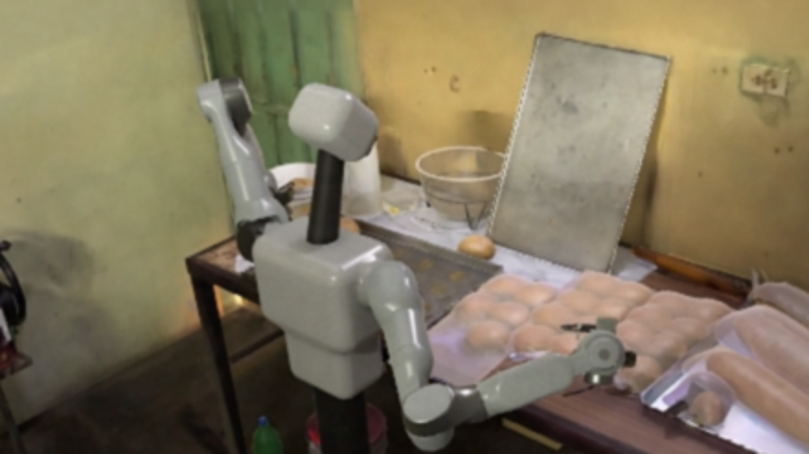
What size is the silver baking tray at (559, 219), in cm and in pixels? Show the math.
True span ≈ 64.8 cm
Opposite edges: (548, 262), (603, 44)
Apparent span = sqrt((603 - 548)^2 + (262 - 44)^2) = 225 px
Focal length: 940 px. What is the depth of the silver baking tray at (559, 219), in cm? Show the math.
Depth = focal length * true span / apparent span = 940 * 64.8 / 225 = 270.7 cm
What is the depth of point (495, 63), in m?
2.978
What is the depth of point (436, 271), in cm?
281.8
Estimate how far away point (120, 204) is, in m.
3.917
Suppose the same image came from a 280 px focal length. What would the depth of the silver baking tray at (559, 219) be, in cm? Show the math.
Depth = focal length * true span / apparent span = 280 * 64.8 / 225 = 80.6 cm
